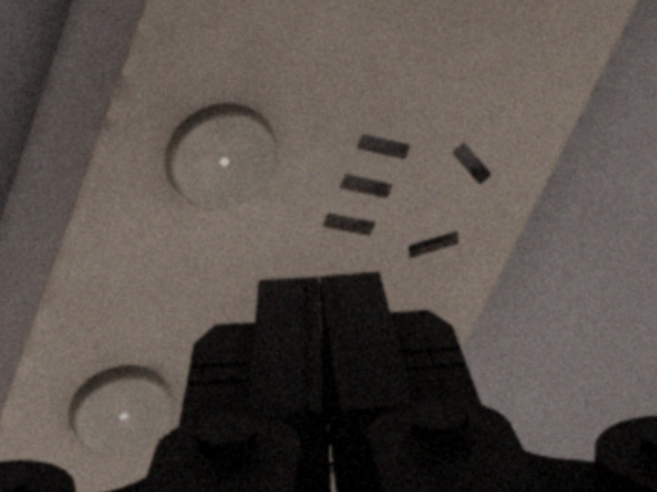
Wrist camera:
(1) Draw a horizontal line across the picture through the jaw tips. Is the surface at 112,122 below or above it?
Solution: Above
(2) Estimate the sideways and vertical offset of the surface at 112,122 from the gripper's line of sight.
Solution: Left: 2.6 centimetres, up: 2.1 centimetres
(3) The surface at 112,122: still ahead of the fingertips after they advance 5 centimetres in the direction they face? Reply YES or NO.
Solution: NO
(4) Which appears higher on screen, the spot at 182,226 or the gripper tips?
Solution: The spot at 182,226
